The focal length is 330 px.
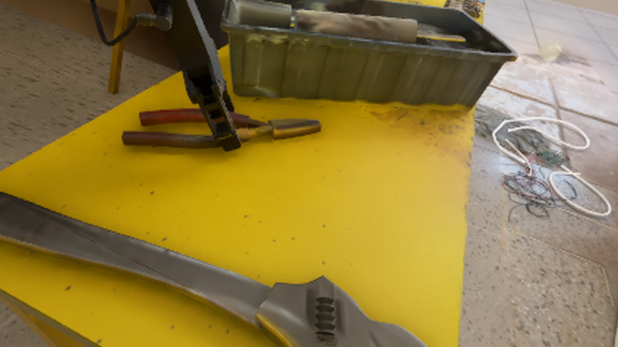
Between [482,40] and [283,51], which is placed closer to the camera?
[283,51]

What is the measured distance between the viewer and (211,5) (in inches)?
24.36

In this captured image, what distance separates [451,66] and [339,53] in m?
0.14

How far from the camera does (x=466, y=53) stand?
38.9 cm

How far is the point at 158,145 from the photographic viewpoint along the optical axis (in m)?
0.32

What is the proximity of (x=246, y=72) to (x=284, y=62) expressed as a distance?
46 mm

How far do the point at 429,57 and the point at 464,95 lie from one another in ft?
0.29

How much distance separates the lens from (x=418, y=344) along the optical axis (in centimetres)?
19.3

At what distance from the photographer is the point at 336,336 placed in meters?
0.19

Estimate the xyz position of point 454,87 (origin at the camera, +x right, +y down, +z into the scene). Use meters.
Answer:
(0.184, -0.107, 0.430)

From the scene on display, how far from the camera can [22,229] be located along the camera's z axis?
22.5cm

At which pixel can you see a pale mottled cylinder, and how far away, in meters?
(333, 25), 0.364 meters

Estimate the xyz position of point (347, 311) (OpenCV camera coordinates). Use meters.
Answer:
(0.024, 0.086, 0.204)

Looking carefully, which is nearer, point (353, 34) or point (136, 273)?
point (136, 273)

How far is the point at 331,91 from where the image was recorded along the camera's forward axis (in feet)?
1.39

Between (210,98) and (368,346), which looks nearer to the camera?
(368,346)

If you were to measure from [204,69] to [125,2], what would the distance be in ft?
4.33

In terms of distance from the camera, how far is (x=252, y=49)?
370 mm

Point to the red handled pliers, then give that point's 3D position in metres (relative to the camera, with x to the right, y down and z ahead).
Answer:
[293,128], at (-0.017, -0.047, 0.361)
